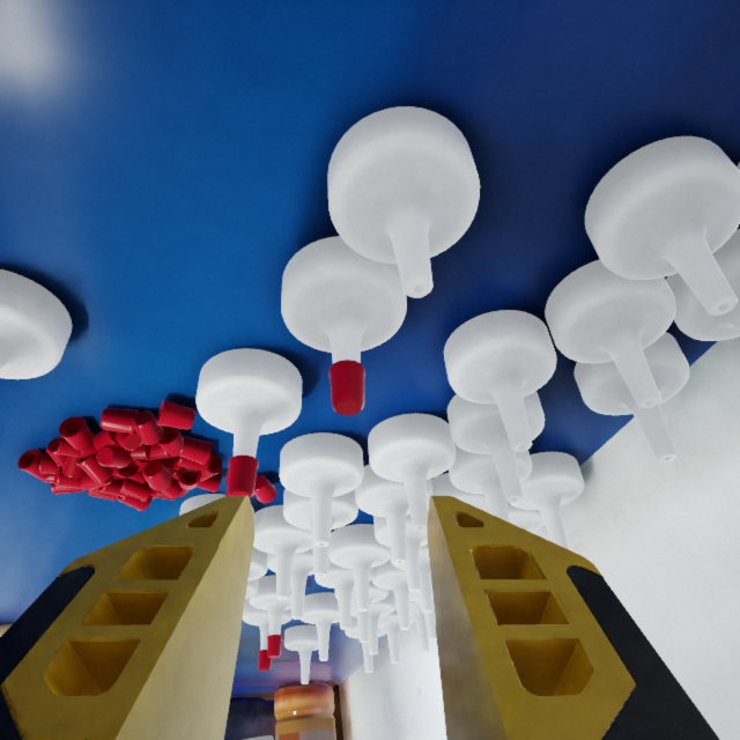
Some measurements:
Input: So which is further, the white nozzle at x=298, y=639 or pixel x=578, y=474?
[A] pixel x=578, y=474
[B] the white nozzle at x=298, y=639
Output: B
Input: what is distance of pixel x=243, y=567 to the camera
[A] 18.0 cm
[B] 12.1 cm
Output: B
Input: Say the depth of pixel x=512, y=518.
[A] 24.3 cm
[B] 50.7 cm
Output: A
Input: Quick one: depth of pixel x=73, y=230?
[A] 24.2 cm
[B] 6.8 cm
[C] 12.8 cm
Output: C
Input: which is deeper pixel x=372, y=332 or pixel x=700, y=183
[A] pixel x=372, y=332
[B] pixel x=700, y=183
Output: A
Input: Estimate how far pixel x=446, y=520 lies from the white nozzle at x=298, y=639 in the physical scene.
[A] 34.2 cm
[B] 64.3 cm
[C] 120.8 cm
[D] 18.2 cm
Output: A
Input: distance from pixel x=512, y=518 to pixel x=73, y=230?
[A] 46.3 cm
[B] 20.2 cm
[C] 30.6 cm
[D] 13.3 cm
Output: B
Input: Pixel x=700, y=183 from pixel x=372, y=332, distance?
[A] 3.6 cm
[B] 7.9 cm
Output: B
